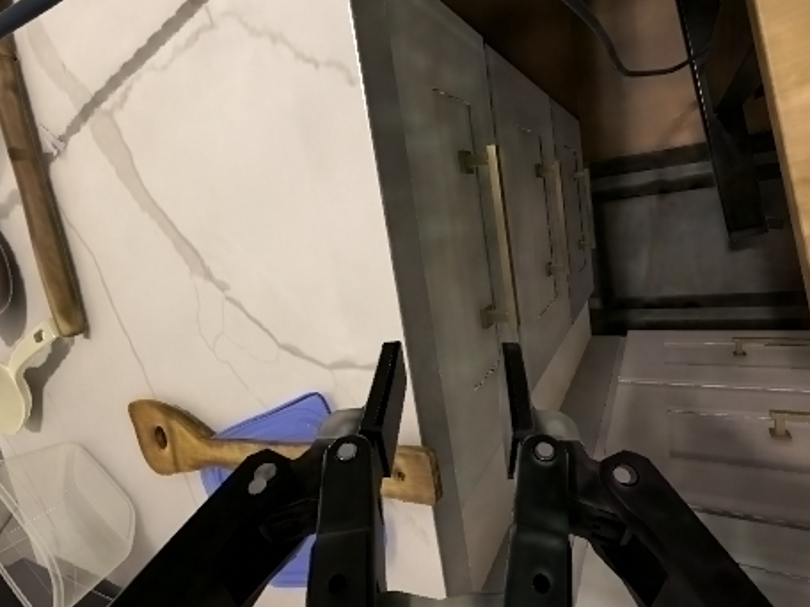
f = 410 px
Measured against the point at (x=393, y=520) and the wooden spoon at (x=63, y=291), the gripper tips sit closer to the point at (x=393, y=520).
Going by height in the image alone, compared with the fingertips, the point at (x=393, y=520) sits lower.
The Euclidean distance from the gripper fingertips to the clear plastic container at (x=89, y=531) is 415 mm.
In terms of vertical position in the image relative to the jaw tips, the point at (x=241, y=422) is further down.
